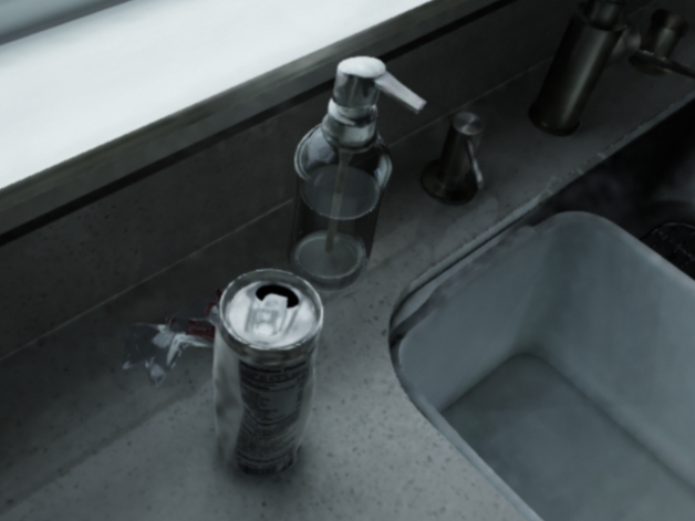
Measured from the camera, the glass soap dispenser bottle @ column 351, row 186 is 50.4 cm away.
The metal drink can has a width of 6.2 cm.
